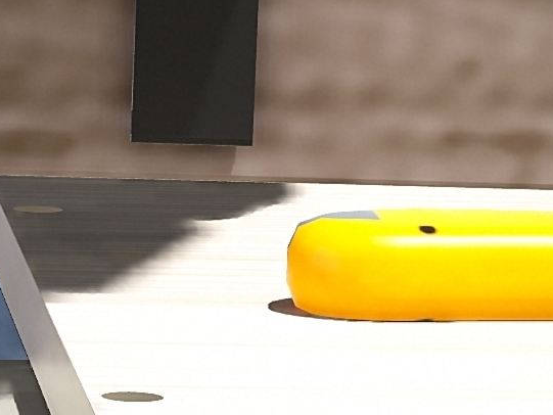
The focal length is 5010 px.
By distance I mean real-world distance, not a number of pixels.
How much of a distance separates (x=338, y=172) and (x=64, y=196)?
1.204ft

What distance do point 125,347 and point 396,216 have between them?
0.073m

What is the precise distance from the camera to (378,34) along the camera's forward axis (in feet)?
2.128

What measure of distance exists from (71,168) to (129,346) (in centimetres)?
17.6

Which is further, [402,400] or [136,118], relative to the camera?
[402,400]

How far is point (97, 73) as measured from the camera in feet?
2.124

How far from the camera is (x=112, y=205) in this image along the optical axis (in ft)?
3.289

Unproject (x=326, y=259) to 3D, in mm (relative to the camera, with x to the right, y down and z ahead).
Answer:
(9, 9, 859)

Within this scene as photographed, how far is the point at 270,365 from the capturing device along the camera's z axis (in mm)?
808

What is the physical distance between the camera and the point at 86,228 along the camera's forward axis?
96.7 cm

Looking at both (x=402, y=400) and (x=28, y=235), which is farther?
(x=28, y=235)

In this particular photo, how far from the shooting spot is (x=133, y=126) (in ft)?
2.105

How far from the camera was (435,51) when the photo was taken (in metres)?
0.649

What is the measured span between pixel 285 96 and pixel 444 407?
13.5cm

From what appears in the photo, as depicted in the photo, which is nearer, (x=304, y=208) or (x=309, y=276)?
(x=309, y=276)

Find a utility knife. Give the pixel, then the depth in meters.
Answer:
[371,283], 0.857 meters

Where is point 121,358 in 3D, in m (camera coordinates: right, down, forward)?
(-0.025, 0.024, 0.810)

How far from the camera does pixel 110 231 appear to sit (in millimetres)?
964
